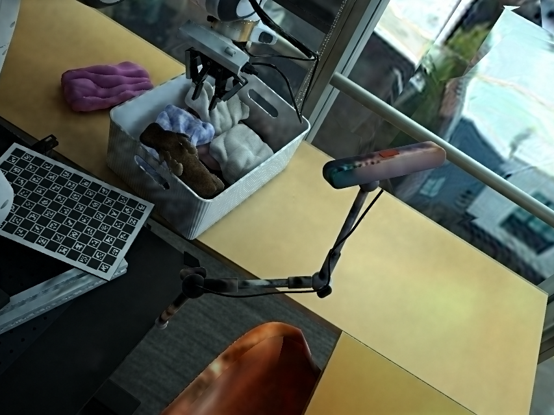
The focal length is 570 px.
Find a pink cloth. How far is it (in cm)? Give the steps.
Location: (128, 83)
Edges: (64, 93), (149, 78)
Apparent size = √((149 − 64)² + (93 − 78)²) = 86 px
True size ≈ 20.6 cm
Depth = focal length × true size / apparent size = 570 × 20.6 / 86 = 136.5 cm
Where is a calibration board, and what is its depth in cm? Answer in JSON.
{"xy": [53, 213], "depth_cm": 108.2}
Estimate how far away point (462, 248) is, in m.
1.540
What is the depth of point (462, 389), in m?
1.280
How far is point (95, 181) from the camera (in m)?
1.157
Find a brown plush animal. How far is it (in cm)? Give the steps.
Location: (199, 182)
Edges: (150, 123), (217, 192)
Apparent size = √((217 − 150)² + (192 − 123)²) = 96 px
True size ≈ 19.0 cm
Depth = focal length × true size / apparent size = 570 × 19.0 / 96 = 112.8 cm
